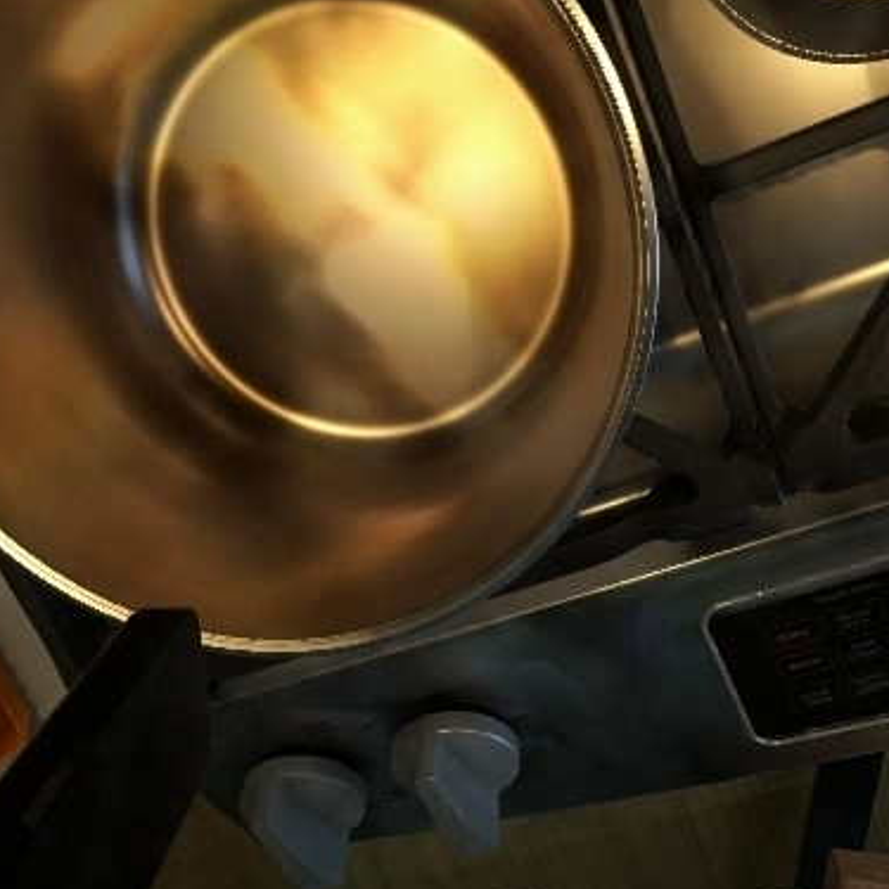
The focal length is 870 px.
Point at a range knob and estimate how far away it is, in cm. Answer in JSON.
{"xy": [314, 819], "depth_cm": 35.6}
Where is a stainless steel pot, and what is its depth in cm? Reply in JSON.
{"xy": [190, 316], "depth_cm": 28.2}
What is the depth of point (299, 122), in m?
0.261
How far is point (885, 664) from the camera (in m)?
0.343
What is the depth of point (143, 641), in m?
0.090
